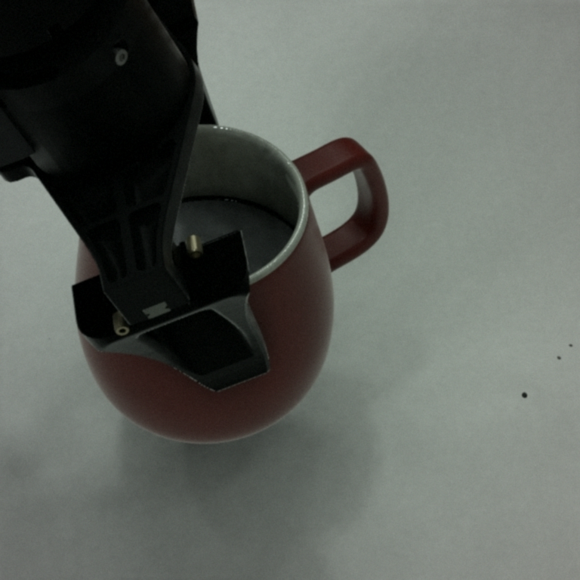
Is the spot at pixel (329, 88) or is the spot at pixel (159, 426) the farther one from the camera?
Answer: The spot at pixel (329, 88).
please estimate depth for the spot at pixel (566, 107)
Answer: 900 mm.
How far away from the viewer does the spot at pixel (270, 575) sit?
Answer: 755 mm.
What's the distance to the spot at pixel (247, 526) from the camera position?
Answer: 769 mm.
Judging from the image, how far is the spot at pixel (118, 414) from the spot at pixel (566, 107)?
Answer: 240 mm.
Where along the depth axis is the spot at pixel (118, 414), counting from the camera?
Answer: 802 mm.
How far is the spot at pixel (572, 498) from me, looking through this camera?
Answer: 773 mm.
